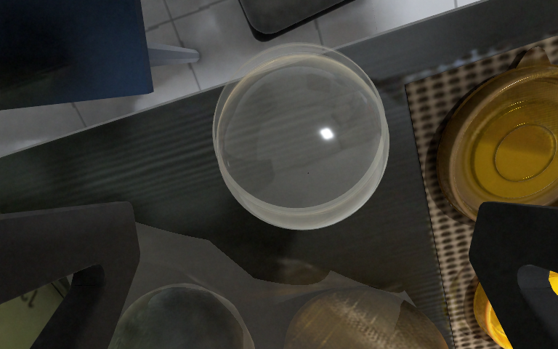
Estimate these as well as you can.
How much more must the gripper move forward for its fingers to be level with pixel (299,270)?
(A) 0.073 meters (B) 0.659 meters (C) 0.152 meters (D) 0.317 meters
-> (A)
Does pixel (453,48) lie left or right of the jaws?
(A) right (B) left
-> (A)
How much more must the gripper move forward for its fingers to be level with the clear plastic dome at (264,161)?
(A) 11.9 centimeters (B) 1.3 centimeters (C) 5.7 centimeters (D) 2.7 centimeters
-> (D)
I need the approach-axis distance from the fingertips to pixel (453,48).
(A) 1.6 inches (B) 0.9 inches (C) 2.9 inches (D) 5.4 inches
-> (C)
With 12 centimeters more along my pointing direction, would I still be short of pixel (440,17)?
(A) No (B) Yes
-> (A)
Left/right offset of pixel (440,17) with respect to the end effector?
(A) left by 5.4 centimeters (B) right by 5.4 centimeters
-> (B)
